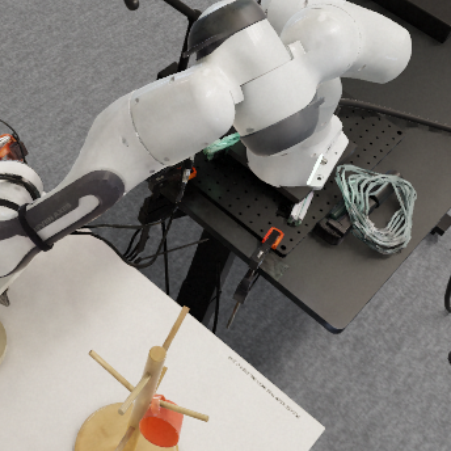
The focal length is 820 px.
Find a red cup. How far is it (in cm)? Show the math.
Pixel: (169, 425)
Opposite edges: (145, 413), (180, 431)
Span in pixels = √((180 - 145)² + (431 - 413)²) = 39 px
True span ≈ 5.3 cm
Depth = focal length × true span / span in pixels = 820 × 5.3 / 39 = 111.4 cm
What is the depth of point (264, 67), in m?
1.043
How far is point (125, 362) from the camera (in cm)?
140.0
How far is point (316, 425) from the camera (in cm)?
135.8
